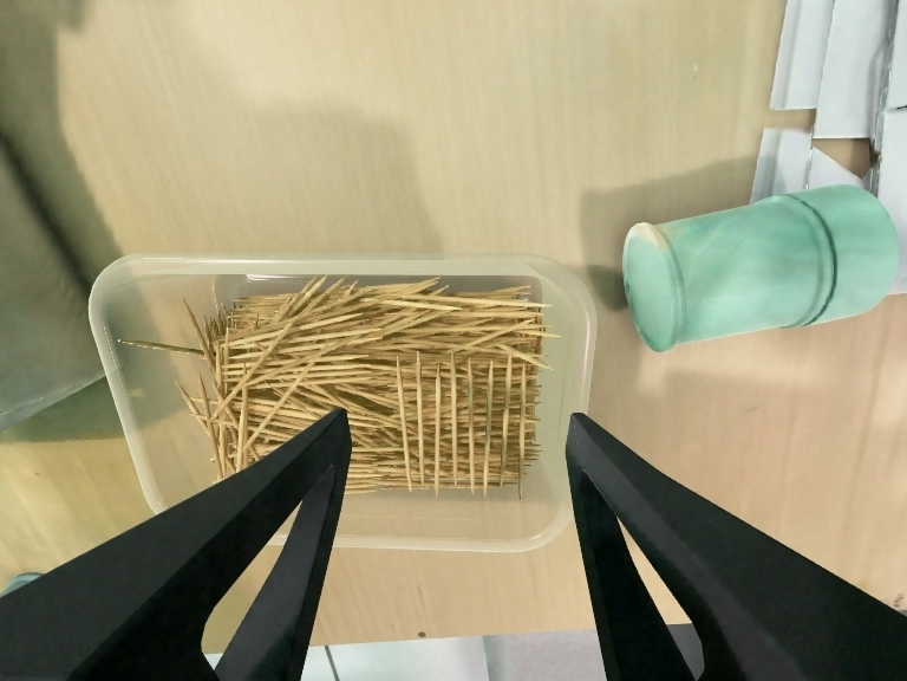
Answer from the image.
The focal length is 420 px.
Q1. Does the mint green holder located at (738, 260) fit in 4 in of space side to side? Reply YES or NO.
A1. YES.

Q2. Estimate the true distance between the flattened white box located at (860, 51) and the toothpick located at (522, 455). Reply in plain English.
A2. About 7.5 in apart.

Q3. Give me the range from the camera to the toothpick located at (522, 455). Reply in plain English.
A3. Depth: 6.7 in.

